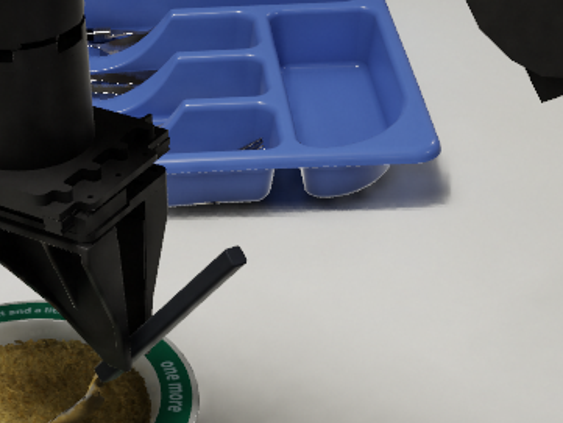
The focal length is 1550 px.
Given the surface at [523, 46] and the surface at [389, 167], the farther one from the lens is the surface at [389, 167].
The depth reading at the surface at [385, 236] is 95.7 cm.
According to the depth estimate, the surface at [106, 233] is 63.5 cm from the camera.
